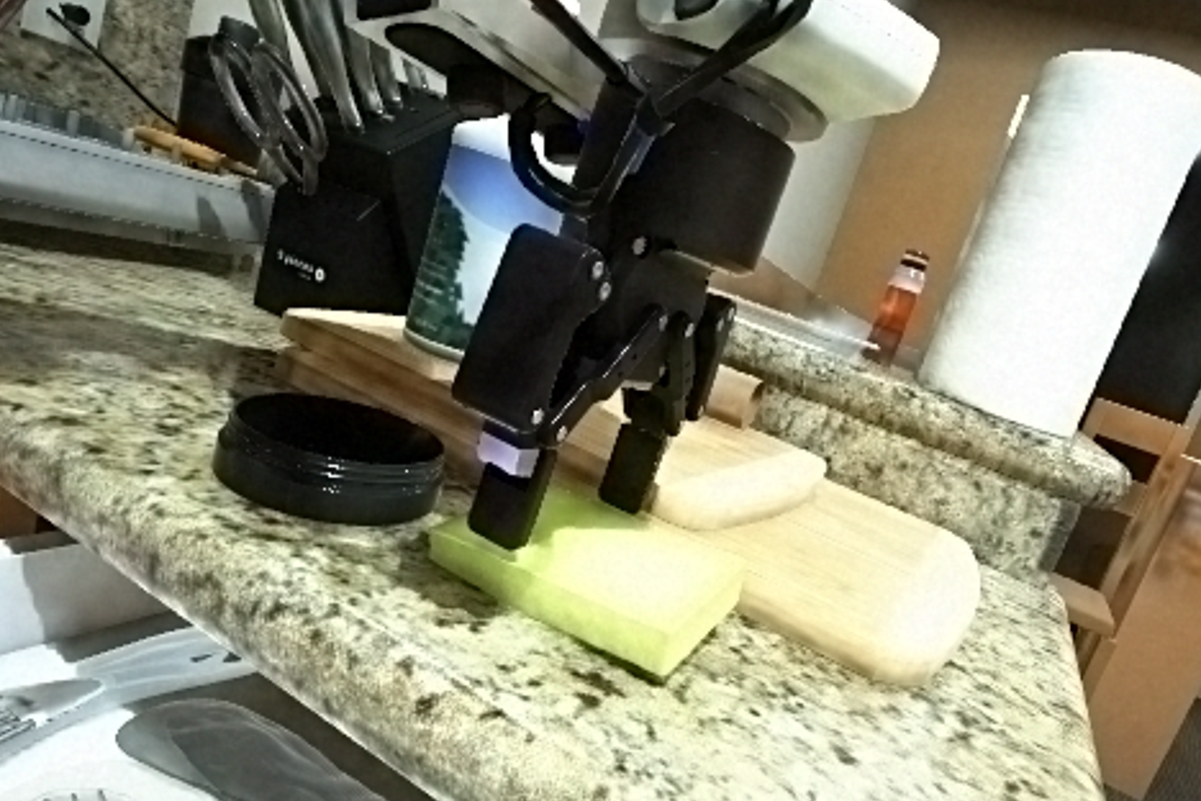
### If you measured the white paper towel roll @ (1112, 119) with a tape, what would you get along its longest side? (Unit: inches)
11.1

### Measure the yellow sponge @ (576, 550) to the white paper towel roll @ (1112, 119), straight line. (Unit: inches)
20.5

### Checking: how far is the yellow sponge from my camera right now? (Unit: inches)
12.3

